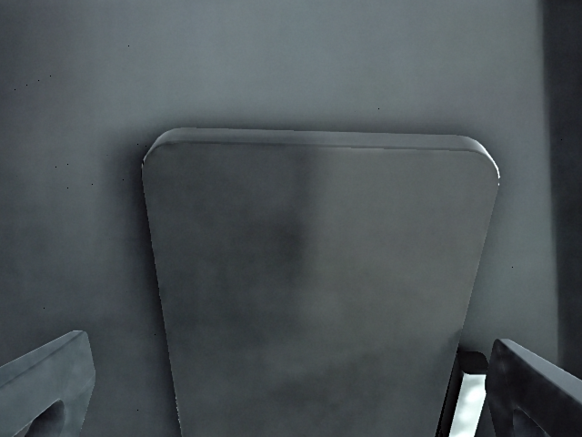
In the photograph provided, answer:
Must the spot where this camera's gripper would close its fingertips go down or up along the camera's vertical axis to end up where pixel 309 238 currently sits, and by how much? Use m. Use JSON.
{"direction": "up", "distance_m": 0.027}

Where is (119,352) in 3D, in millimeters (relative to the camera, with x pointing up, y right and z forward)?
(-39, -50, 149)

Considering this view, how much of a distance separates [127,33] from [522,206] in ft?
0.31

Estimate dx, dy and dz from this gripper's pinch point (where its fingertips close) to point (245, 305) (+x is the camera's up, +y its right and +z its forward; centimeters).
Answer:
(1.0, -1.1, 1.0)

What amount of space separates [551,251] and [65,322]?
13.1 centimetres

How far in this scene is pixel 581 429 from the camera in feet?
0.25

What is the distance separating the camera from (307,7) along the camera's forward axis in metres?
0.10

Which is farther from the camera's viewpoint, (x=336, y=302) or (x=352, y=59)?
(x=336, y=302)

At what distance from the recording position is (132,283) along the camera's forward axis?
0.14 meters

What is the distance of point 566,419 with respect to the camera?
82mm

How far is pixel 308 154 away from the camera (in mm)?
103

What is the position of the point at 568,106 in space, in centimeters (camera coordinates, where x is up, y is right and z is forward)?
(2.4, 5.9, 10.7)

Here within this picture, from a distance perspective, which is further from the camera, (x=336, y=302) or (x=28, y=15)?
(x=336, y=302)

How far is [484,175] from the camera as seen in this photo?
104 mm

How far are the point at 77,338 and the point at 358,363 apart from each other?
0.07m

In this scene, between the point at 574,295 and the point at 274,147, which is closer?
the point at 274,147

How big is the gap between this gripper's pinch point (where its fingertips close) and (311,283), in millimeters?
17

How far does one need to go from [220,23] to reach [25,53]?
41 millimetres

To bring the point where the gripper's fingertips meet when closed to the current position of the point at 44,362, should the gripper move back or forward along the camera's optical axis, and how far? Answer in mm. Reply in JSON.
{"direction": "back", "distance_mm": 21}

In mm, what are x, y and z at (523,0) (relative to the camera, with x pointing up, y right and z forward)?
(42, 44, 96)

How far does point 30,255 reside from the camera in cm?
13.1

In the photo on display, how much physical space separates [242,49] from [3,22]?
0.05m

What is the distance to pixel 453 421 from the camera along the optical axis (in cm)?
14.7

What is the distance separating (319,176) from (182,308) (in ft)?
0.16

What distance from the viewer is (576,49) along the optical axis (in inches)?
3.97
